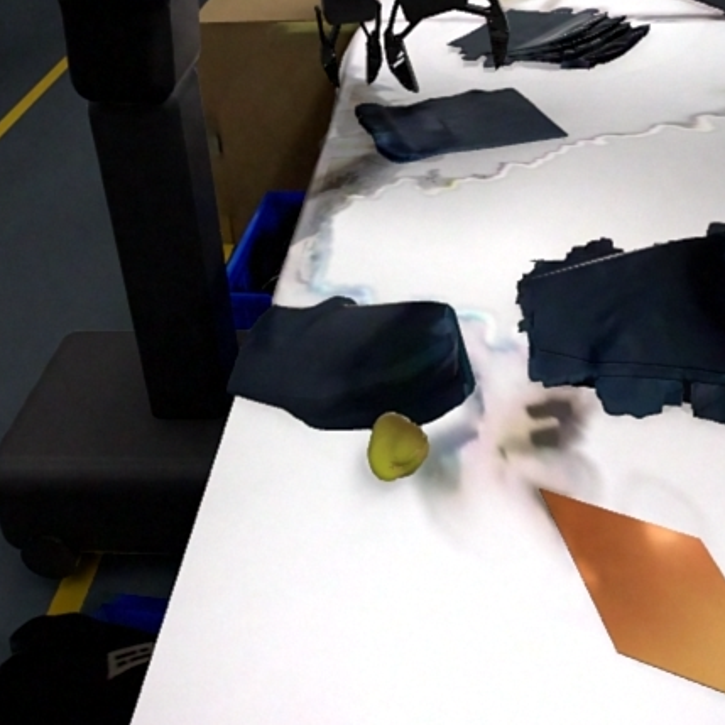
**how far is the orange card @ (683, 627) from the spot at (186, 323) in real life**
3.6 ft

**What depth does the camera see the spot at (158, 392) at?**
5.9 ft

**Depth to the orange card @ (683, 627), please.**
2.6 ft

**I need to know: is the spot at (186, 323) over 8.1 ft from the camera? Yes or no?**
No

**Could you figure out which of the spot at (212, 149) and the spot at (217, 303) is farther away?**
The spot at (212, 149)

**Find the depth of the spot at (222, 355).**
5.8 ft

